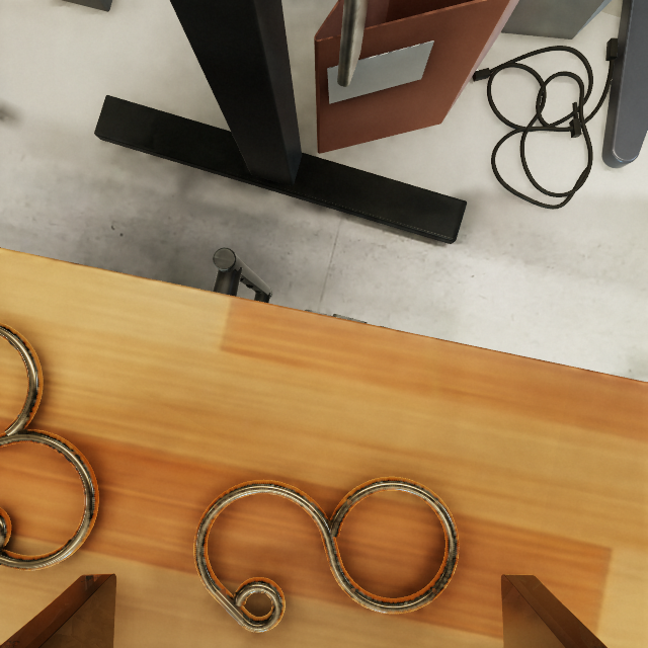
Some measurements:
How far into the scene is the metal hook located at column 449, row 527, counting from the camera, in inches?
~4 inches
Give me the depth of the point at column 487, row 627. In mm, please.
~117 millimetres
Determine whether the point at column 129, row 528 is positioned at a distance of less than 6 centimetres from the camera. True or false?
false
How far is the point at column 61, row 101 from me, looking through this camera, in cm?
~71 centimetres
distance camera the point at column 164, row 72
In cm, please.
~71 centimetres
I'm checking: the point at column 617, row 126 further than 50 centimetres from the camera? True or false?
true
